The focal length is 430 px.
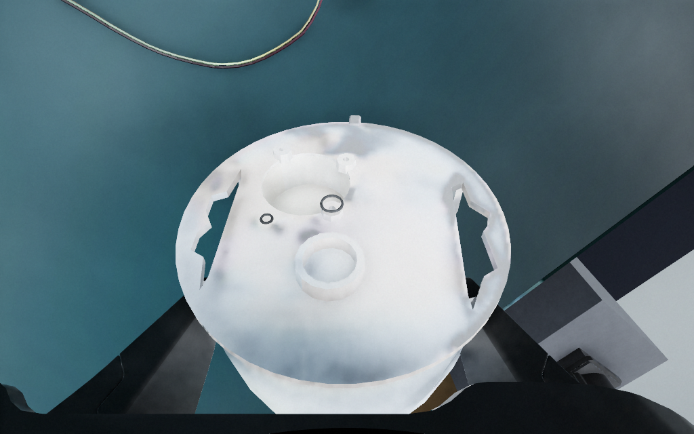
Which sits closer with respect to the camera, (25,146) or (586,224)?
(25,146)

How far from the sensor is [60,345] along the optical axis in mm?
258

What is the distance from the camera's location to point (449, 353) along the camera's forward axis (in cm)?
9.6

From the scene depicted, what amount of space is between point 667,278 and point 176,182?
1.85 m

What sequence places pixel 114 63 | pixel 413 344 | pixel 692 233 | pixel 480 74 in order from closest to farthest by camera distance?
pixel 413 344
pixel 114 63
pixel 480 74
pixel 692 233

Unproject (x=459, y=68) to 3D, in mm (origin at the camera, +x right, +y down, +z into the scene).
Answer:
(52, -68, 198)

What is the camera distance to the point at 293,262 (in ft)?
0.37

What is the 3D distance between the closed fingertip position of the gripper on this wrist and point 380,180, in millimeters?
36

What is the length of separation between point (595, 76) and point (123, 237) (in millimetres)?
249

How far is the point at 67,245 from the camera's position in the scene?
0.718ft

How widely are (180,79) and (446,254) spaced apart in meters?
0.14

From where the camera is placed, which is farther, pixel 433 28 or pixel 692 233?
pixel 692 233

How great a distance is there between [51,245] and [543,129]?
25.7 cm

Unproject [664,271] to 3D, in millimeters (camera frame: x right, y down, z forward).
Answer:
(1124, 193, 1535)

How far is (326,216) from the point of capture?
0.395 ft

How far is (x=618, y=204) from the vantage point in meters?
0.27

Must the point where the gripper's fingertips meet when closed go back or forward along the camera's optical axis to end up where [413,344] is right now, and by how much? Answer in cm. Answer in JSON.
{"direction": "back", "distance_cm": 3.3}

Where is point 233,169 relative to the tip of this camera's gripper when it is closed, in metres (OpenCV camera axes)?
(-0.031, -0.037, 0.005)

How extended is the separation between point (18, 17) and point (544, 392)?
0.21m

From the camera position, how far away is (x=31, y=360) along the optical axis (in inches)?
10.29

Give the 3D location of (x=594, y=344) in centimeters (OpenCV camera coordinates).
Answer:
(20.4, 10.5, 35.8)

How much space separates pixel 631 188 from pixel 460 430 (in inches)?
11.63

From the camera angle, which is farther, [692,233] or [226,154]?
[692,233]

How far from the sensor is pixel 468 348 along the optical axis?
0.380ft

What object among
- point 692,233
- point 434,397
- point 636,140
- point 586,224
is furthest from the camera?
point 692,233

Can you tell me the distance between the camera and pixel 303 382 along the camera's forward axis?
0.09m

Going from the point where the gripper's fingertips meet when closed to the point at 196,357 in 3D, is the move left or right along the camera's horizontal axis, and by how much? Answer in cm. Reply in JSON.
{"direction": "left", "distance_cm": 3.4}
